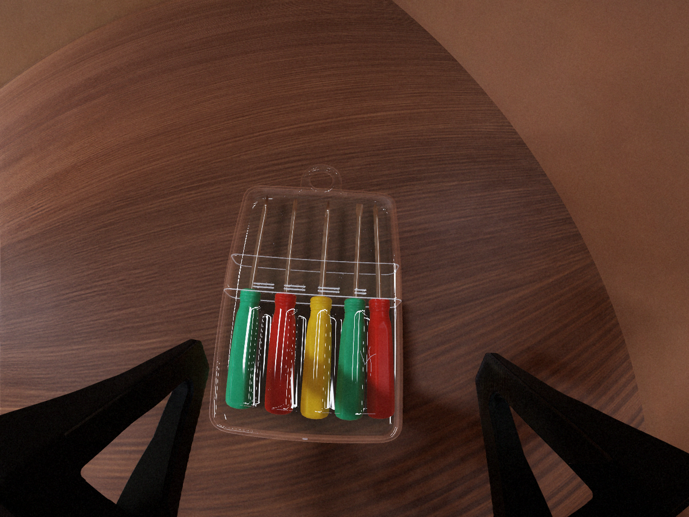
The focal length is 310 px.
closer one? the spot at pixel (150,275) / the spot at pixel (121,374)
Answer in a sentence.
When the spot at pixel (150,275) and the spot at pixel (121,374) are compared by distance to the camera, the closer is the spot at pixel (121,374).
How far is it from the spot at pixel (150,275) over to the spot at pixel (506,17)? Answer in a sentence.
From the spot at pixel (150,275) to the spot at pixel (506,17) it is 29.3 centimeters.
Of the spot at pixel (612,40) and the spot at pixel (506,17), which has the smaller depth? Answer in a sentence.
Weighing the spot at pixel (612,40) against the spot at pixel (506,17) for camera distance, the nearer is the spot at pixel (612,40).
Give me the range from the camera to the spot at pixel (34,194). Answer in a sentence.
Seen from the camera, the spot at pixel (34,194) lies at a depth of 15.0 centimeters.
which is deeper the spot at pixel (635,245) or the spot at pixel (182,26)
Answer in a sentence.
In terms of distance to the camera, between the spot at pixel (635,245) and the spot at pixel (182,26) the larger belongs to the spot at pixel (182,26).
